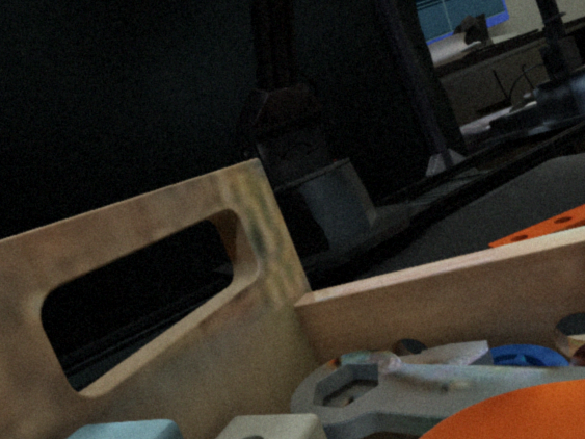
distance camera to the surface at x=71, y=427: 9.6 cm
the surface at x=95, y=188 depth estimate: 56.2 cm
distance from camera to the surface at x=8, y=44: 52.6 cm
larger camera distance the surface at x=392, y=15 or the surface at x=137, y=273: the surface at x=392, y=15
